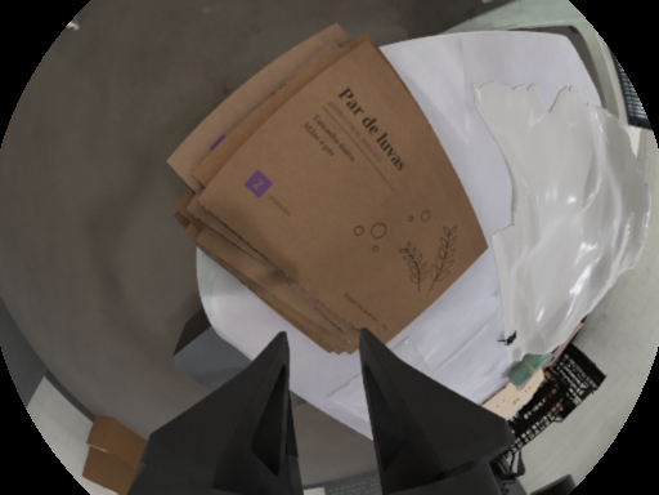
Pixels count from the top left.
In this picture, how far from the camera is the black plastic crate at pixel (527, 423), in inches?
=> 15.7
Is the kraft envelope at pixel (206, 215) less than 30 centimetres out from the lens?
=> yes
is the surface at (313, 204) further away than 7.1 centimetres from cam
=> yes
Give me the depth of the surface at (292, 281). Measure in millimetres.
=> 151
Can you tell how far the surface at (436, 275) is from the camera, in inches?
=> 6.6
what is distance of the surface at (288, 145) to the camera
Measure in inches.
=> 4.5
